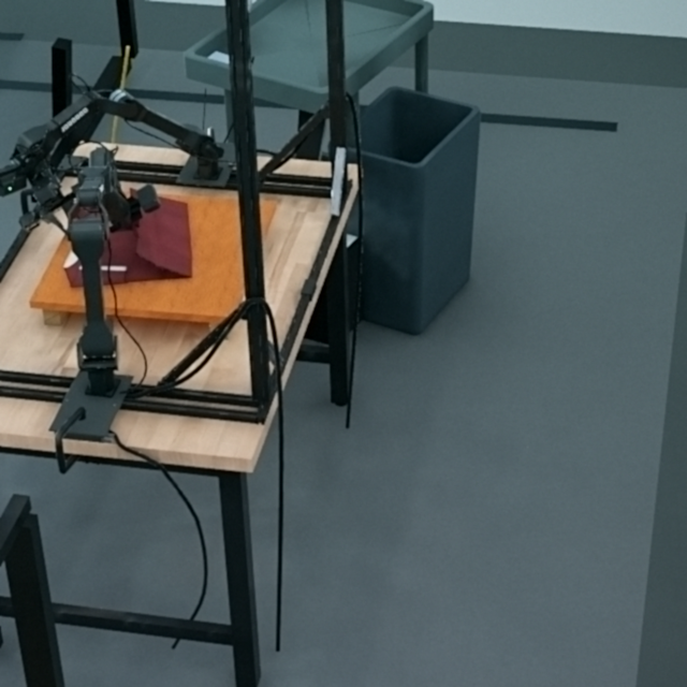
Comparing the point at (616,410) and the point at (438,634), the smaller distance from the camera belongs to the point at (438,634).
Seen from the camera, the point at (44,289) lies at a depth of 4.32 metres.
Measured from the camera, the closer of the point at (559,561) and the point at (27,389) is the point at (27,389).
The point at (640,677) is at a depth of 4.42 metres.
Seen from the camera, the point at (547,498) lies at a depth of 4.94 metres.
